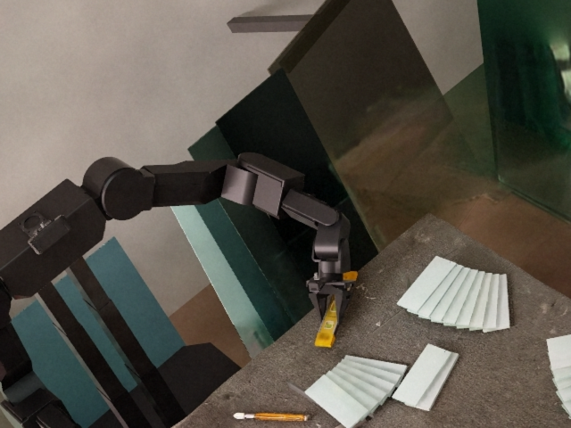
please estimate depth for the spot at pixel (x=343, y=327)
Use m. Around 3.09 meters
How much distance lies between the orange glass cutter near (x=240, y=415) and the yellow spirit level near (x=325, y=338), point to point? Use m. Around 0.26 meters
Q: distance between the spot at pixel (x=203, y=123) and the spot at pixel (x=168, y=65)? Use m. Around 0.25 meters
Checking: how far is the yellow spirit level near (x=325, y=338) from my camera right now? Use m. Around 3.04 meters
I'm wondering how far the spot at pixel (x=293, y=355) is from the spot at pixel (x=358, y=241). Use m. Around 0.90 meters
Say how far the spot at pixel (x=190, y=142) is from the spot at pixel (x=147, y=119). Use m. Around 0.19 meters
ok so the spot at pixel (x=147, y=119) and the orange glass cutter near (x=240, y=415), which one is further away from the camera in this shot The spot at pixel (x=147, y=119)
